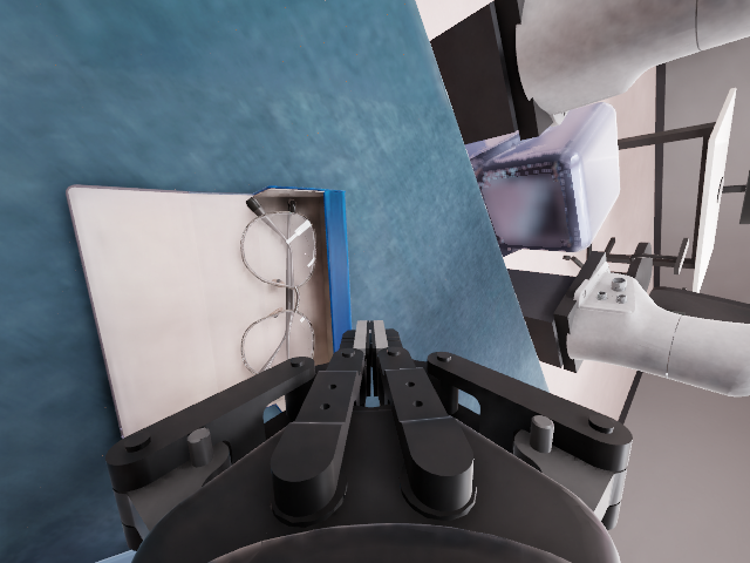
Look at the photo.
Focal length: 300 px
Operator question: how far should I jog the arm left/right and up/down to center on the round metal frame glasses near (274, 235)? Answer in a sentence. Translate 6.3 centimeters to the left and 5.2 centimeters up.
how far to the point at (270, 114) from gripper tips in each direction
Answer in a sentence. It needs 6.7 centimeters to the left, 13.1 centimeters up and 7.9 centimeters forward.
What forward advance puts the fingertips level with the round metal frame glasses near (274, 235)? Tell me briefly. 5.9 centimeters along the approach axis.
What's the planar correction from the current tool axis to the point at (58, 215)? Tell me briefly. Approximately 15.5 centimeters to the left and 6.4 centimeters up.
Lining up with the point at (128, 12) — what's the left/right and up/down move for the gripper? Answer in a sentence. Translate 12.4 centimeters to the left and 16.6 centimeters up.
